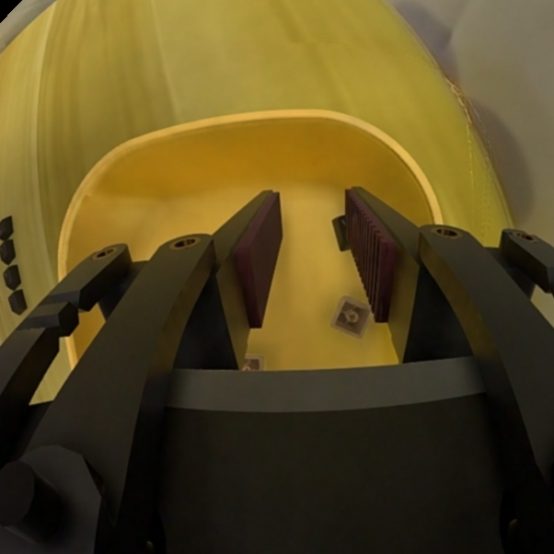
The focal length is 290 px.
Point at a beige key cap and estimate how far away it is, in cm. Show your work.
Location: (346, 316)
Endpoints: (344, 333), (358, 300)
Size in the image = sqrt((358 - 344)**2 + (333 - 300)**2) = 36 px
True size ~ 1.8 cm
Distance = focal length * true size / size in the image = 290 * 1.8 / 36 = 14.5 cm
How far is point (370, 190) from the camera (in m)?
0.13
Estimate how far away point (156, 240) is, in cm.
14.7
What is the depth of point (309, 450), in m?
0.02
